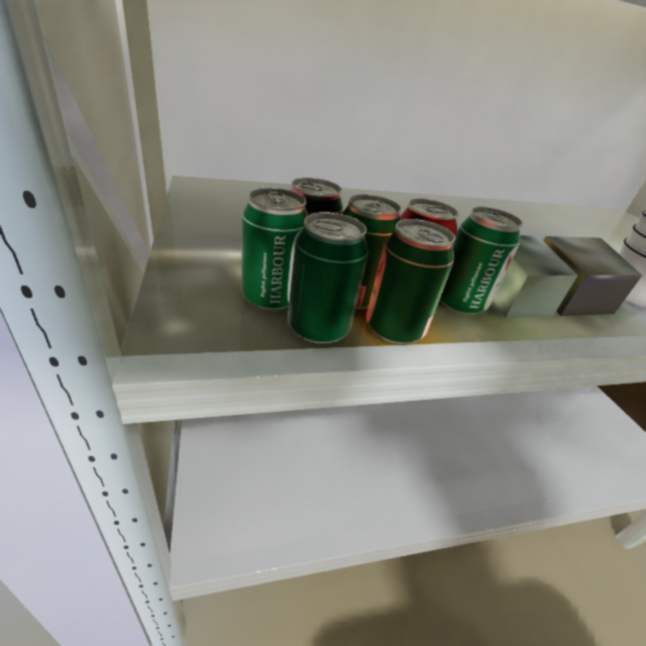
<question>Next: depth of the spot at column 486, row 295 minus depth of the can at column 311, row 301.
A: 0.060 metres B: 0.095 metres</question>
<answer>B</answer>
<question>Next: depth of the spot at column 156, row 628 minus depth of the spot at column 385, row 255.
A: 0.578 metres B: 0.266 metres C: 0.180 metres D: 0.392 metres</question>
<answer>B</answer>
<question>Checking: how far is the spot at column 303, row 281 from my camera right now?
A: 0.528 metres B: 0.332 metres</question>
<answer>B</answer>
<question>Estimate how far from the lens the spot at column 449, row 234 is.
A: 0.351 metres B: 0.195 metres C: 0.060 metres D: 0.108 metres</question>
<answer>A</answer>
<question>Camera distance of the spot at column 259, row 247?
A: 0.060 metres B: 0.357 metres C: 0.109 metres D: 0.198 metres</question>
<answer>B</answer>
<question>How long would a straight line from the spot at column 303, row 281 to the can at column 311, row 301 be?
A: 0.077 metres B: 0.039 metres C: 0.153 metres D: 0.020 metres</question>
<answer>D</answer>
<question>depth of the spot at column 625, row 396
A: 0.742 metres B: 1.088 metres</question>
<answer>B</answer>
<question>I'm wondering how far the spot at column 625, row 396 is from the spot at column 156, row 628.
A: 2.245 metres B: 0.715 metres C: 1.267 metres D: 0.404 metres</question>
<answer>C</answer>
